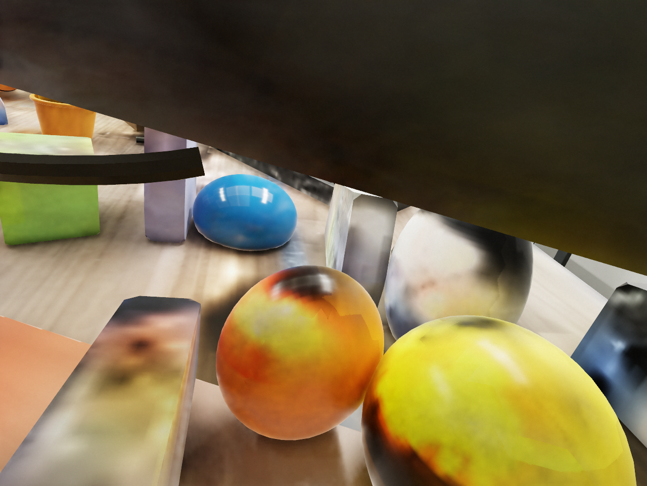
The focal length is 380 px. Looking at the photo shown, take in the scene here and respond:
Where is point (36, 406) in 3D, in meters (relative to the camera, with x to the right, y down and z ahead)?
(-0.105, 0.059, 0.139)

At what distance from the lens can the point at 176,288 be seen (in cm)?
22.0

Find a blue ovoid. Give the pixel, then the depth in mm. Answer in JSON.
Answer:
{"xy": [225, 199], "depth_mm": 264}

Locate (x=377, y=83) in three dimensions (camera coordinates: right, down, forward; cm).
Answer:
(0.9, -2.6, 6.3)

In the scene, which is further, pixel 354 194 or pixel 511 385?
pixel 354 194

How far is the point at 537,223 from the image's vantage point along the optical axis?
8.4 centimetres

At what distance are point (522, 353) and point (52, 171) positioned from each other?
12.1 cm

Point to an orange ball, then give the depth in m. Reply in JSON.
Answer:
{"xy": [312, 338], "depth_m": 0.116}

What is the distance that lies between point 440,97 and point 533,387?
8.0 cm

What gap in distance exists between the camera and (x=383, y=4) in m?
0.05

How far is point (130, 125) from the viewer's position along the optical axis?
50.1cm

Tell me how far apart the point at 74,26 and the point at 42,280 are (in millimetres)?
171

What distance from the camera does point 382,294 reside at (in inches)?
10.09

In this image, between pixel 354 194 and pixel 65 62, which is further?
pixel 354 194

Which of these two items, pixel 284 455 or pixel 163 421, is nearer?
pixel 163 421

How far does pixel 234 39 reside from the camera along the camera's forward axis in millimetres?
66

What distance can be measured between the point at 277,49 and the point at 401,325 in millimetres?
160

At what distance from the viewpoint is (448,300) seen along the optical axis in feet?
0.58

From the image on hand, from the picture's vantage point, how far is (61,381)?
0.492ft
